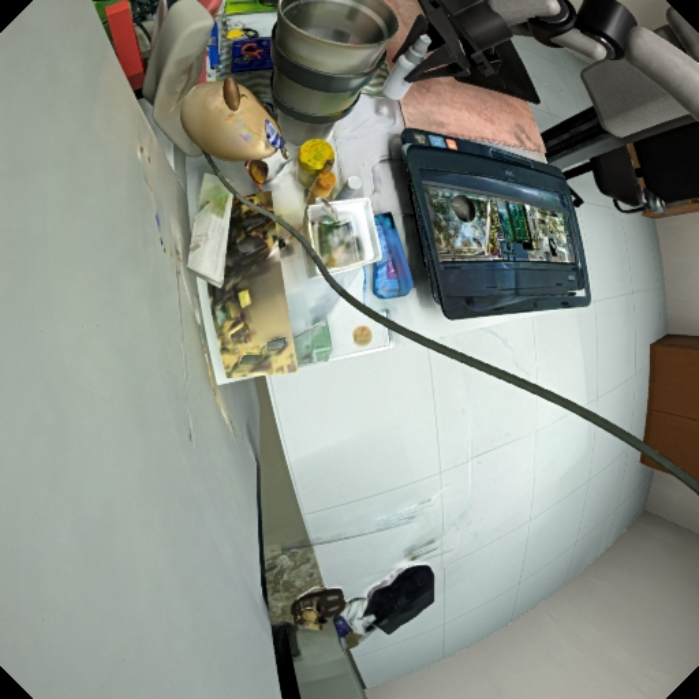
[request] Distance between the dark laptop at (418, 161) and the spot at pixel (448, 363) please
[reply] 102.8 cm.
[request] Compared with the beige plush toy at (246, 135), is the dark laptop at (418, 161) farther from the camera?
[reply] Yes.
[request] What's the z-distance of the spot at pixel (126, 321) from the camera?
[reply] 13.3 cm.
